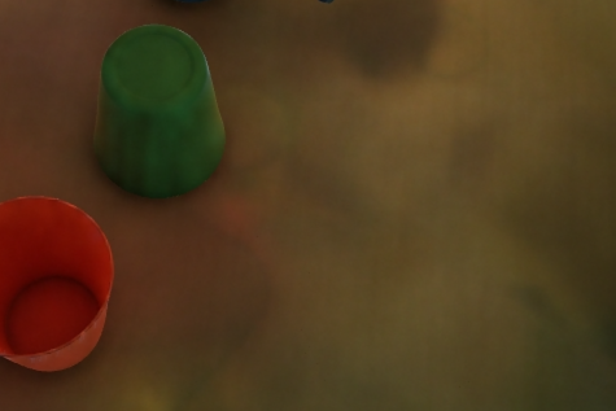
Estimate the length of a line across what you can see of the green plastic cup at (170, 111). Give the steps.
True size: about 6.5 cm
Endpoints: (97, 111), (218, 111)
Apparent size = 218 - 97 = 121 px
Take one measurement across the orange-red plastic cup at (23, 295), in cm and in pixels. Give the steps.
True size: about 8.5 cm
Endpoints: (0, 355), (62, 200)
Apparent size = sqrt((62 - 0)^2 + (355 - 200)^2) = 167 px
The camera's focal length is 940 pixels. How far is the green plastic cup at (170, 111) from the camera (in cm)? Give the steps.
Depth = focal length * true size / apparent size = 940 * 6.5 / 121 = 50.5 cm
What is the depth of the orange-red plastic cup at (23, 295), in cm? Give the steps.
Depth = focal length * true size / apparent size = 940 * 8.5 / 167 = 47.8 cm
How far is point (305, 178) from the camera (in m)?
0.545
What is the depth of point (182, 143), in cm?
49.3
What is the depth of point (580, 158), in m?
0.559
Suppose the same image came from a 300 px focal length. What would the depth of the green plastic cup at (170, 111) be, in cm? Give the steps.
Depth = focal length * true size / apparent size = 300 * 6.5 / 121 = 16.1 cm
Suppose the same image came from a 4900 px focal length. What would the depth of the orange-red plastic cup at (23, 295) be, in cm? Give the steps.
Depth = focal length * true size / apparent size = 4900 * 8.5 / 167 = 249.4 cm
